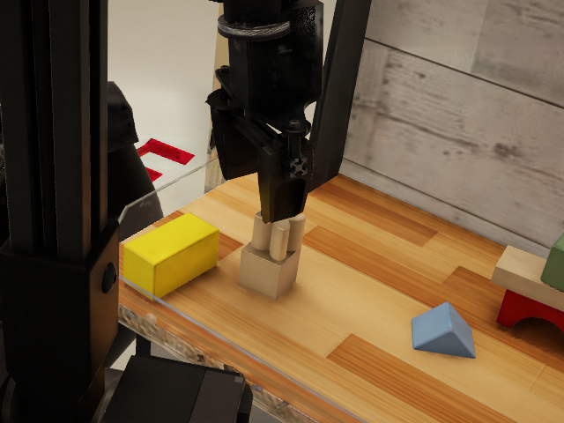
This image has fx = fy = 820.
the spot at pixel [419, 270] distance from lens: 0.58 m
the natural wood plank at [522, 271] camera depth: 0.52 m
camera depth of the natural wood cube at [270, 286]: 0.53 m
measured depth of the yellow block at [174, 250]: 0.52 m
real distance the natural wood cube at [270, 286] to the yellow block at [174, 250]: 0.07 m
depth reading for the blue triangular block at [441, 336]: 0.50 m
